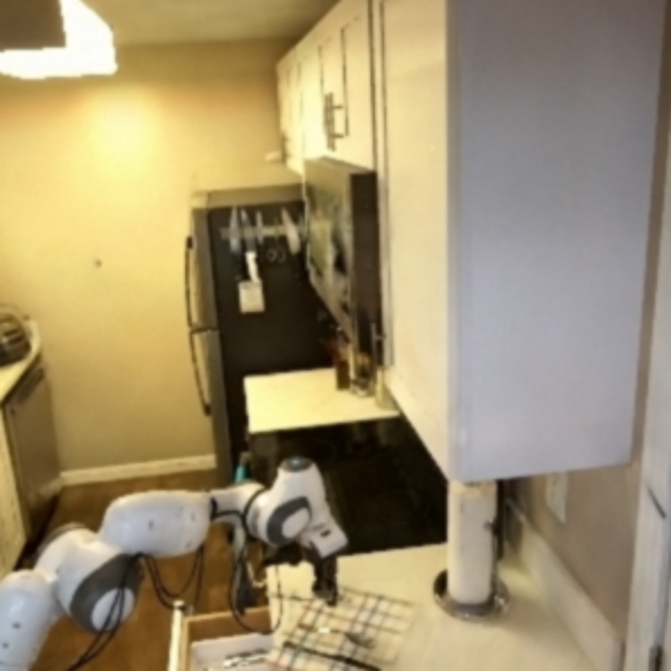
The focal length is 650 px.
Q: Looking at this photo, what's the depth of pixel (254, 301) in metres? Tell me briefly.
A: That's 2.89m.
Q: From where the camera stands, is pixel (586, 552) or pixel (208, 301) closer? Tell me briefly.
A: Pixel (586, 552) is nearer.
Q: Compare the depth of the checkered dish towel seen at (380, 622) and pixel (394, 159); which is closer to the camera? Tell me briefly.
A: Going with pixel (394, 159).
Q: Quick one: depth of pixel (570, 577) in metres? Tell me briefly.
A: I'd estimate 1.48m.
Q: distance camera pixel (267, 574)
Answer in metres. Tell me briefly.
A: I'd say 1.67m.
